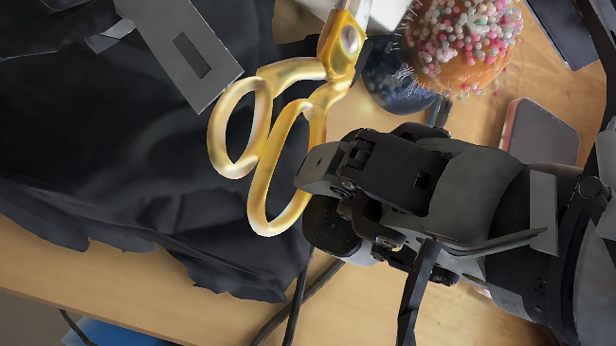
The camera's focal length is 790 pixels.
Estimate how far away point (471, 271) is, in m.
0.301
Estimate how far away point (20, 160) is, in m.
0.378
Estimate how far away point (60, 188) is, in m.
0.388
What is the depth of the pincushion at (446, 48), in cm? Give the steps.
Physical span: about 7.6 cm
Endpoints: (405, 6), (484, 86)
Apparent span = sqrt((484 - 405)^2 + (86 - 6)^2) = 112 px
Distance = focal length * physical span / apparent span = 790 * 7.6 / 112 = 53.6 cm
